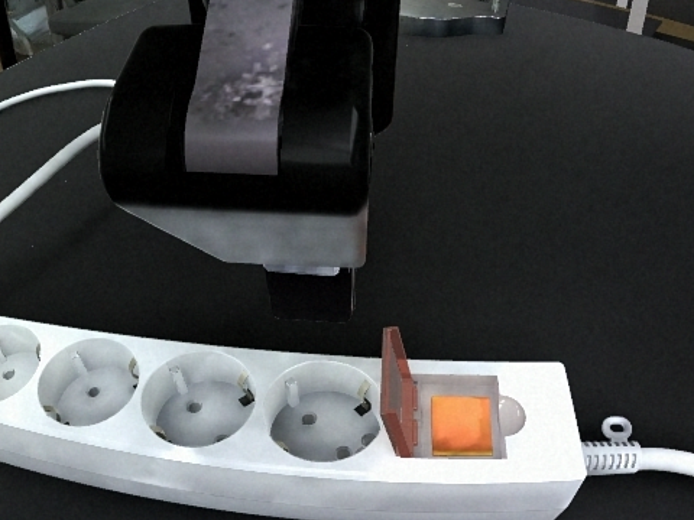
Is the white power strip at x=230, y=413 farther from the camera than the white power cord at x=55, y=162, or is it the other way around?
white power cord

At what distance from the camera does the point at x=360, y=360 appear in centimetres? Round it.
19

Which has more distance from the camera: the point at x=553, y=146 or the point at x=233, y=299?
point at x=553, y=146

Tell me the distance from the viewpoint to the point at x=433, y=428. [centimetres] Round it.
18

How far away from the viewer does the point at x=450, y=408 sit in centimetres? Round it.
18

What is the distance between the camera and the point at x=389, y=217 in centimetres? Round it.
32

